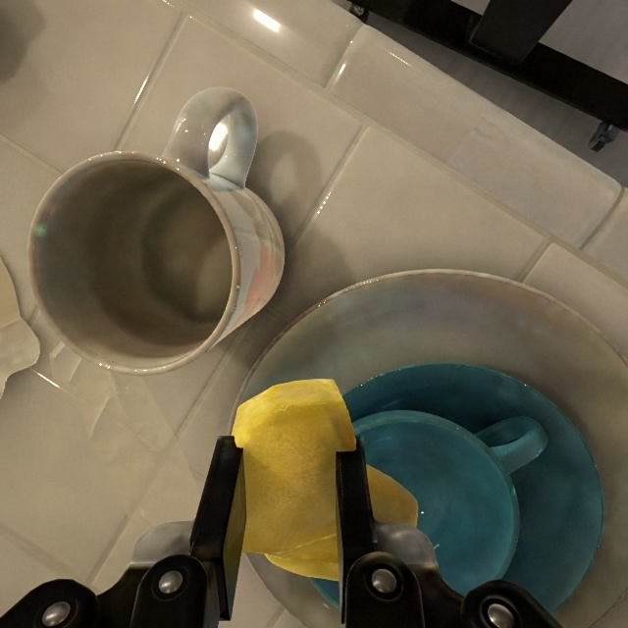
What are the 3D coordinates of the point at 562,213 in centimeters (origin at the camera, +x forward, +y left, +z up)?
(25.7, -12.6, 5.1)

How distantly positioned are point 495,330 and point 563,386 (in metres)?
0.046

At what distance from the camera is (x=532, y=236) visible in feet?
0.857

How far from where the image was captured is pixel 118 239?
0.250 meters

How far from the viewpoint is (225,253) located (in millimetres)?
276

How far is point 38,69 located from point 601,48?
1148 mm

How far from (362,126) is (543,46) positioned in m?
0.930

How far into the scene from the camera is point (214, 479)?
116 mm

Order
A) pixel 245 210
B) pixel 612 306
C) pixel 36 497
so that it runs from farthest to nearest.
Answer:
pixel 36 497 → pixel 612 306 → pixel 245 210

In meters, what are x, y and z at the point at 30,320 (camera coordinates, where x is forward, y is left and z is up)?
(0.306, 0.171, -0.004)

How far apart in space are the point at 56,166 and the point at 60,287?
117 mm

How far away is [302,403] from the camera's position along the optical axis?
0.123m

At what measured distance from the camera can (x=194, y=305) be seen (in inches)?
11.12

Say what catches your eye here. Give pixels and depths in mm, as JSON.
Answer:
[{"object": "white flowered mug", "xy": [140, 267], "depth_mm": 274}]

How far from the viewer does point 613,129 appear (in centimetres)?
100.4

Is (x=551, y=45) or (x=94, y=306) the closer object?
(x=94, y=306)

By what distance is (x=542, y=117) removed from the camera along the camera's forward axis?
1083 mm

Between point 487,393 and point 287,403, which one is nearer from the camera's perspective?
point 287,403
